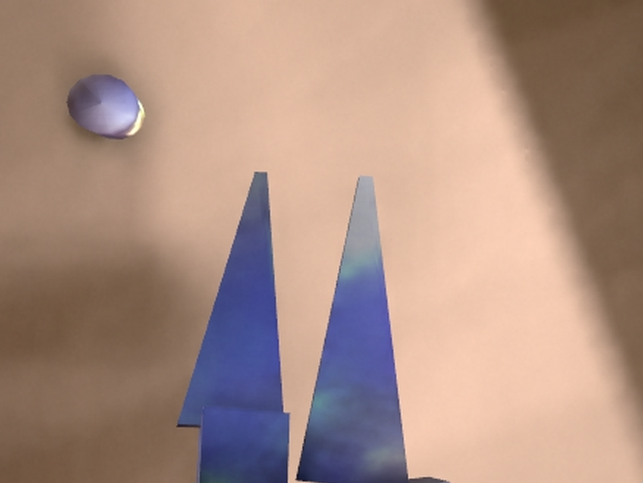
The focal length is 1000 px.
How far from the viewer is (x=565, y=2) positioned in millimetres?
274

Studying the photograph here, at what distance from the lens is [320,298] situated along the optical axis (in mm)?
265

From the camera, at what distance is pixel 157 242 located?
0.880ft

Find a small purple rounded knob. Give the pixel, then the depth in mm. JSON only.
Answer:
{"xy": [115, 115], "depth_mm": 258}

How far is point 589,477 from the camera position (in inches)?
10.16

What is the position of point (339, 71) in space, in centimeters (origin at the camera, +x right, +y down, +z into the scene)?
(0.5, -4.7, 27.3)

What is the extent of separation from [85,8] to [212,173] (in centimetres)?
5.9

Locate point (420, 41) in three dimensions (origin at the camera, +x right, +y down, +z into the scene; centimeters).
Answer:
(2.7, -5.5, 27.4)

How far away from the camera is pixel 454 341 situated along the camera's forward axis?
26.3 centimetres

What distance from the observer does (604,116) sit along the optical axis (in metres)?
0.27

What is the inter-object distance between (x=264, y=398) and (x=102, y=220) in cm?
17.9

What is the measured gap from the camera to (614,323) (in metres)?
0.26

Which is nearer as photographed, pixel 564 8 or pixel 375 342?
pixel 375 342

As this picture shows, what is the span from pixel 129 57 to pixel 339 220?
73mm

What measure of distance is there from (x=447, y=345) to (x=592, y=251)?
1.82 inches

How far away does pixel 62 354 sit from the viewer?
0.27 metres

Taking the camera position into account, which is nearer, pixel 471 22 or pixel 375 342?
pixel 375 342
